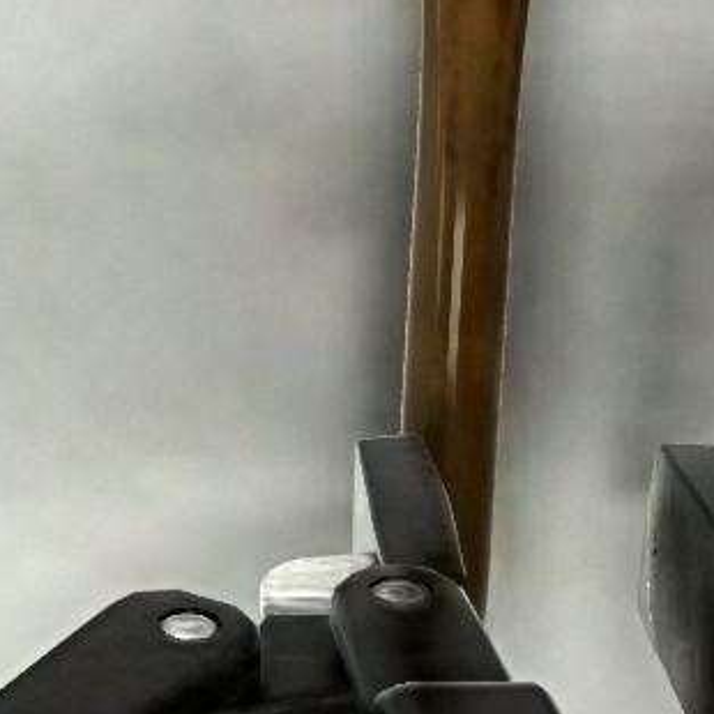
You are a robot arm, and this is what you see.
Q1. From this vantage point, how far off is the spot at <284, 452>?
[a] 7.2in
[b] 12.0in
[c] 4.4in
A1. a

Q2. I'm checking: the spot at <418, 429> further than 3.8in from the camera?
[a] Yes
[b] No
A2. a

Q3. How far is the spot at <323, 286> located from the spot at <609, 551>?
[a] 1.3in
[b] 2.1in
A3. b

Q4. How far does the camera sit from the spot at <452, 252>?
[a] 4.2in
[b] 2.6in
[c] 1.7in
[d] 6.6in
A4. d

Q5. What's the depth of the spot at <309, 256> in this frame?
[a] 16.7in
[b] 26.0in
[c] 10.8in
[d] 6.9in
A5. d

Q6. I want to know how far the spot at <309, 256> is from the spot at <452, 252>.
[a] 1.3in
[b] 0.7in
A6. b

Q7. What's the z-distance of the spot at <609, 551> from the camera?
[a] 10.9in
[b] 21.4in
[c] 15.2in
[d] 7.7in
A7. d

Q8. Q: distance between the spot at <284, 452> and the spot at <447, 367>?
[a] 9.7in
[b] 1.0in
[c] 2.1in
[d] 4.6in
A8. b

